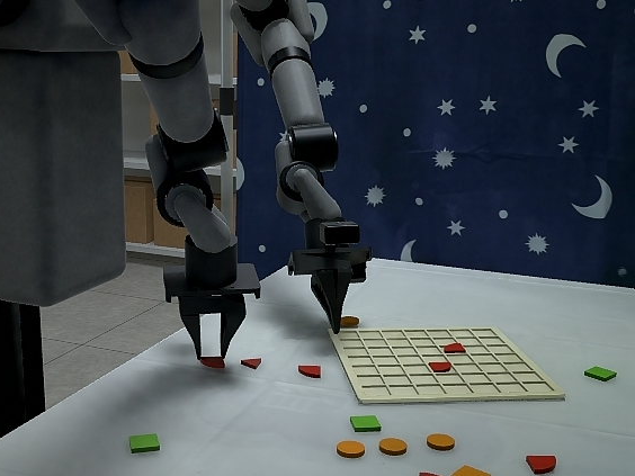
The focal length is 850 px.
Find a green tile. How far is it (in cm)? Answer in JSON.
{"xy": [359, 425], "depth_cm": 81.1}
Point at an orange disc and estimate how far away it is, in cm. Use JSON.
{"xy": [396, 447], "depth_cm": 76.9}
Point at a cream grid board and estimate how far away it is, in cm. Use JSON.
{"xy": [495, 375], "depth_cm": 94.6}
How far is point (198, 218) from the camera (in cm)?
85.4
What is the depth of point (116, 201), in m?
1.025
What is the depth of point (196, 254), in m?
0.890
